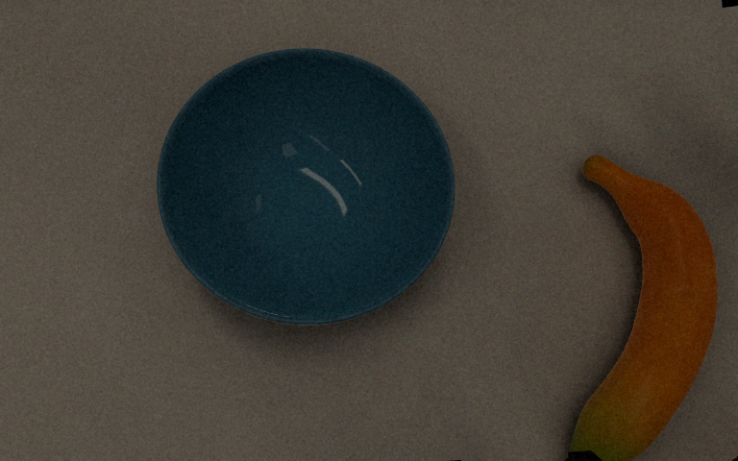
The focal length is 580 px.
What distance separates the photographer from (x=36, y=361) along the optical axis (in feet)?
1.017

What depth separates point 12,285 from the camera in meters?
0.320

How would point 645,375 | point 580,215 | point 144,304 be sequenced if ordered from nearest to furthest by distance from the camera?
point 645,375 → point 144,304 → point 580,215

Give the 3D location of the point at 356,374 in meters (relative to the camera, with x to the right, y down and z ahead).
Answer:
(-0.007, 0.081, 0.326)

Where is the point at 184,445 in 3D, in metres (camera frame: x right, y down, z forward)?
(-0.097, 0.113, 0.306)

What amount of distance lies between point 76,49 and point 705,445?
45.0 centimetres

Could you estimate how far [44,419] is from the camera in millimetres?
302

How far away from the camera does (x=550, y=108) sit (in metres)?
0.392

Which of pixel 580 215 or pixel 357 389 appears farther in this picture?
pixel 580 215

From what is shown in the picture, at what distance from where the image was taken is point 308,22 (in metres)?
0.392

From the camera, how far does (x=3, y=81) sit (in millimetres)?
355

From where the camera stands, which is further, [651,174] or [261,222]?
[651,174]

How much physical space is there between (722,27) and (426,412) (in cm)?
35.7

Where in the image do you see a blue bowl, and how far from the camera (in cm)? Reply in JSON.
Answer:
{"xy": [312, 167], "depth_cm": 35.1}

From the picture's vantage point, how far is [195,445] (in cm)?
30.6

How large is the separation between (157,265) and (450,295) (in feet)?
0.562

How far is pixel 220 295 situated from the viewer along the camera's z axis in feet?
0.870

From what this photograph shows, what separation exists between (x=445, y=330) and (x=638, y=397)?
0.348 feet
